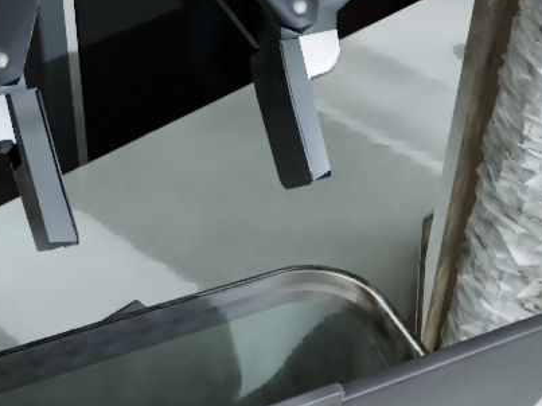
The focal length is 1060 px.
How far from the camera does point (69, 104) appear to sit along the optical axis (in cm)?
195.3

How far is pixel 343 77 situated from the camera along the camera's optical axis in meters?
1.00

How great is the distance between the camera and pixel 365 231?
0.82m

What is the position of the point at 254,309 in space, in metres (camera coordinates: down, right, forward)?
(0.046, -0.007, 0.455)

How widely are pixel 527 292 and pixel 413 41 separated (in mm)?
543

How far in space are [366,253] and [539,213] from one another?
280mm

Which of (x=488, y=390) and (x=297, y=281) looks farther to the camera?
(x=297, y=281)

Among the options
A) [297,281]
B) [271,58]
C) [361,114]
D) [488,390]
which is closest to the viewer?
[271,58]

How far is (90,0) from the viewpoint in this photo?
187.8cm

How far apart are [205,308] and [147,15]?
160.7 centimetres

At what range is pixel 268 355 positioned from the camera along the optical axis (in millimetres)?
472

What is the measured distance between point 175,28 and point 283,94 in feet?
5.97

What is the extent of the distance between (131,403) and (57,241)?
21.2cm

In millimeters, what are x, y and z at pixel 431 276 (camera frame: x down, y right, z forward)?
(46, 101, 668)

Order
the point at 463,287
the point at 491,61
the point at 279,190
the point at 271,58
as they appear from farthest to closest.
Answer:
1. the point at 279,190
2. the point at 463,287
3. the point at 491,61
4. the point at 271,58

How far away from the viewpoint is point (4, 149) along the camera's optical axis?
260mm

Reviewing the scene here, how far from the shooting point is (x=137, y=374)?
44.2cm

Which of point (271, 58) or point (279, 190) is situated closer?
point (271, 58)

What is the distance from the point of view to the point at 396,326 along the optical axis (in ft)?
1.43

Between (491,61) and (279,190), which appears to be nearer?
(491,61)

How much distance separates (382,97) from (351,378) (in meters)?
0.54

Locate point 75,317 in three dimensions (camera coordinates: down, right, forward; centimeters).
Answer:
(7.9, -13.4, 73.9)

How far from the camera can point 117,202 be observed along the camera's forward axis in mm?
839
